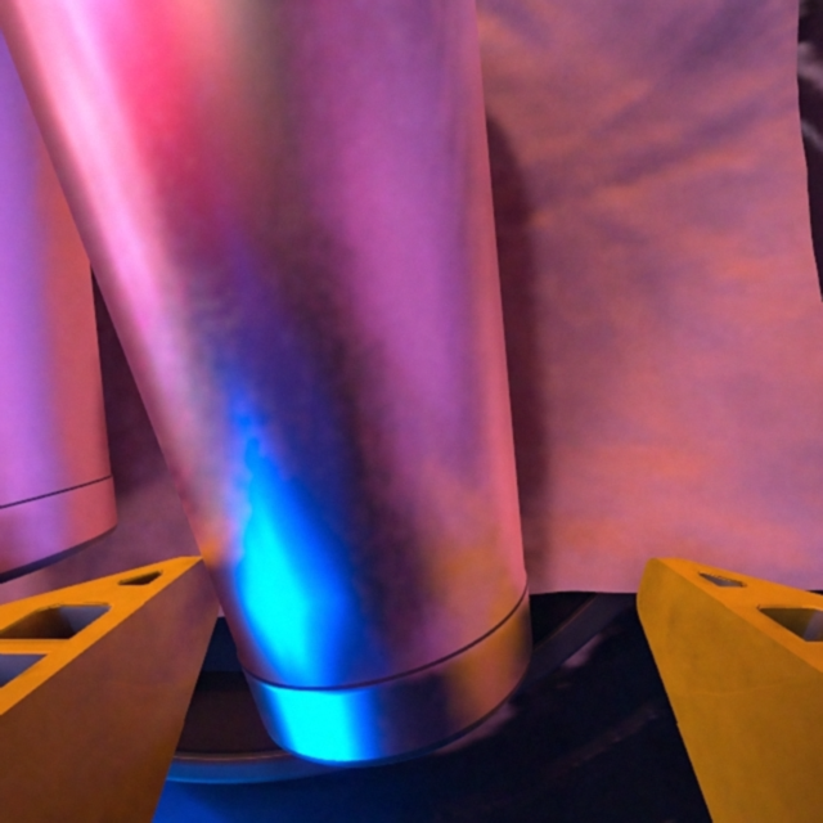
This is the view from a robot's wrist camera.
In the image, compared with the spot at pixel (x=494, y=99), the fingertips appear lower.
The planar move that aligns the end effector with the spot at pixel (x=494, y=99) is 2.0 centimeters right and 9.6 centimeters up.
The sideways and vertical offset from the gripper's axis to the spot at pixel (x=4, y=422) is 8.6 centimeters left and 2.9 centimeters up.
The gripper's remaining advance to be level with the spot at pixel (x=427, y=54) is 1.0 centimeters.
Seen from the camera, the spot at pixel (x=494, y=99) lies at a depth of 13.5 centimeters.
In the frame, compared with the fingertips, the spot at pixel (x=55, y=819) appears lower.
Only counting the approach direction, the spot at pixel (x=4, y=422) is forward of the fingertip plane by 1.3 centimeters.
